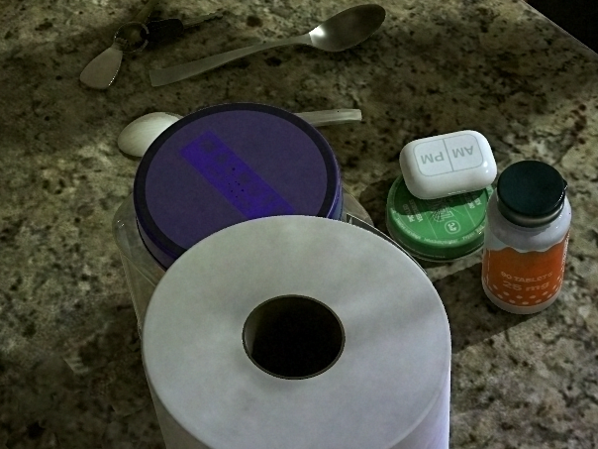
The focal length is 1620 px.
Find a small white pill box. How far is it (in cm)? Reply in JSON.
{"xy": [448, 156], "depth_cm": 104.6}
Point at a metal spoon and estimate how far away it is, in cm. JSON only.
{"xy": [333, 41], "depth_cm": 116.1}
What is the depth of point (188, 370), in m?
0.692
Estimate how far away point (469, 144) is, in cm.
105.0
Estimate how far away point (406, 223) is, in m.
1.046
